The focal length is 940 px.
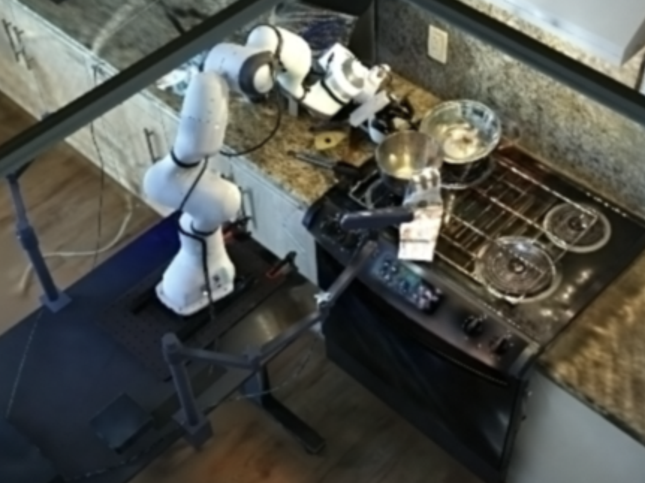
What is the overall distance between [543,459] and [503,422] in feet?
0.645

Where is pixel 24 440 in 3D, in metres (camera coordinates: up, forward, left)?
(-0.486, 2.299, 0.727)

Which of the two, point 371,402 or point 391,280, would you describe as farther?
point 371,402

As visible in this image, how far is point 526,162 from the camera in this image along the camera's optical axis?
9.343 feet

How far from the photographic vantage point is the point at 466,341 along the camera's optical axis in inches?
97.77

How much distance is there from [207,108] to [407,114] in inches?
29.00

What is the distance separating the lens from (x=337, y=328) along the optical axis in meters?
3.115

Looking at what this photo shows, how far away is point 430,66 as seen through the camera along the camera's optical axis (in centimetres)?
301.0

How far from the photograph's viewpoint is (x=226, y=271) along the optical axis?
2558 millimetres

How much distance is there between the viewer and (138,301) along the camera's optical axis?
2.595m

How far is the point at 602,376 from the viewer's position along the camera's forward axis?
2367mm

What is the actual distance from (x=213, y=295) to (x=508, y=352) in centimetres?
80.5

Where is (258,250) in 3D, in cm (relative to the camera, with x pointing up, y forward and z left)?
(-2.6, 273.9, 18.7)

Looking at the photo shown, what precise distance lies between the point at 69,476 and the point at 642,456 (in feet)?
4.702

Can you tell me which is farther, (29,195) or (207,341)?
(29,195)

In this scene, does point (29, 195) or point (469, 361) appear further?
point (29, 195)

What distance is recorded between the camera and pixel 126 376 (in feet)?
8.119

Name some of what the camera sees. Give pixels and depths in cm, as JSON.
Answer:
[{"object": "deep steel bowl", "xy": [413, 147], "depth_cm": 278.5}, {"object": "shallow shiny steel bowl", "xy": [473, 129], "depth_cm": 287.8}]
